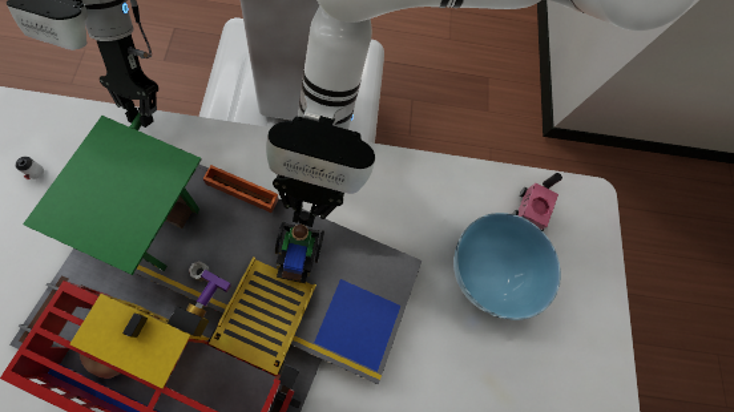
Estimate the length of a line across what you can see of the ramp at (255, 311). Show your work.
True span ~ 9.5 cm
Edge pixels: (230, 301), (296, 329)
Span in pixels = sqrt((296 - 230)**2 + (329 - 301)**2) = 72 px
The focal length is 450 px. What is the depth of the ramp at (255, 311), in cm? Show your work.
Distance from the camera = focal length * true span / span in pixels = 450 * 9.5 / 72 = 59.4 cm
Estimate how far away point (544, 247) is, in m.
0.667
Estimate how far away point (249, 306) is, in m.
0.607
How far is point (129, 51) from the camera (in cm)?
62.6
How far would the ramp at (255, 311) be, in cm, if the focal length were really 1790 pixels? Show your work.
Distance from the camera = focal length * true span / span in pixels = 1790 * 9.5 / 72 = 236.2 cm
